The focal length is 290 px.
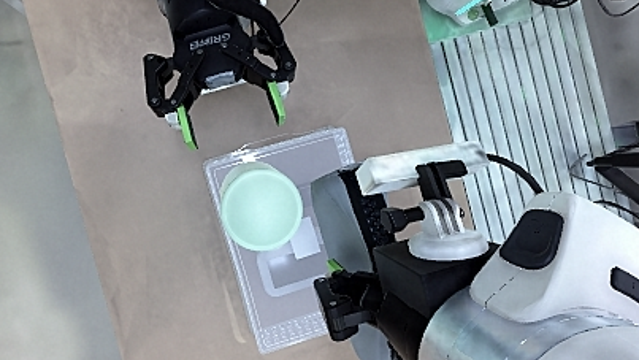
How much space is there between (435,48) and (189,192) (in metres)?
0.594

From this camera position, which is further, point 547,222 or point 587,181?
point 587,181

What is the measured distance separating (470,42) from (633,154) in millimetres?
335

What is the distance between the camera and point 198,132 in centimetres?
42.6

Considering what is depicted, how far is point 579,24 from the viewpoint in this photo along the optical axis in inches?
30.72

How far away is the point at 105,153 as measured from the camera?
15.26 inches

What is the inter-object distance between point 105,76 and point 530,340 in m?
0.523

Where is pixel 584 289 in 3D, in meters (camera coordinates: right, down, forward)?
(0.100, 0.043, 0.145)

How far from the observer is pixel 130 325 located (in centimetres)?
40.7

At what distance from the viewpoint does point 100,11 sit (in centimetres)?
37.8

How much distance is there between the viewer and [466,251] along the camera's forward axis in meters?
0.175

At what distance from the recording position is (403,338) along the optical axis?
193 mm

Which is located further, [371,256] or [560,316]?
[371,256]

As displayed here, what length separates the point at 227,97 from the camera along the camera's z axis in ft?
1.433

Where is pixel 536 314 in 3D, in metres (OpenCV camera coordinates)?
(0.079, 0.051, 0.136)

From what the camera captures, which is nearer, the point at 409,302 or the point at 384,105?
the point at 409,302

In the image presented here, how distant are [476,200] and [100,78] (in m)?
0.766

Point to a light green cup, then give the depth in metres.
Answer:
[254, 206], 0.227 metres
